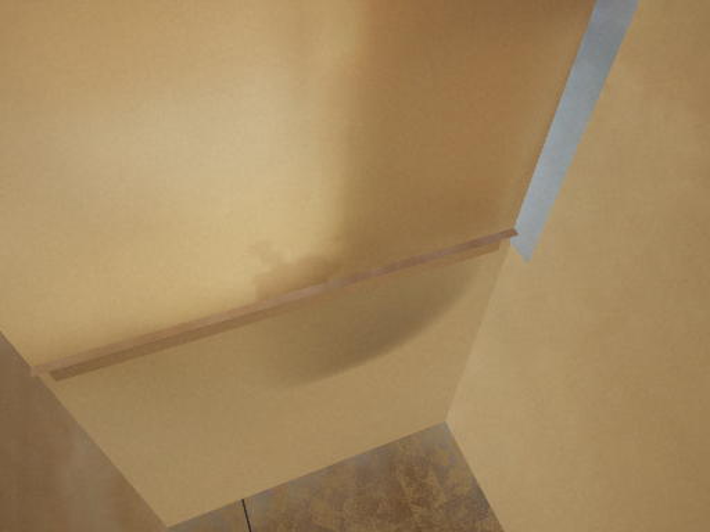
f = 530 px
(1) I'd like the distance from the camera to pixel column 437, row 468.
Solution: Pixel column 437, row 468 sits about 4.4 feet away.
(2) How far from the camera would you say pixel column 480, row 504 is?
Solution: 4.3 feet, roughly.
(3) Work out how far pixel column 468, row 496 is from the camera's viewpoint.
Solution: The camera is 4.3 feet from pixel column 468, row 496.
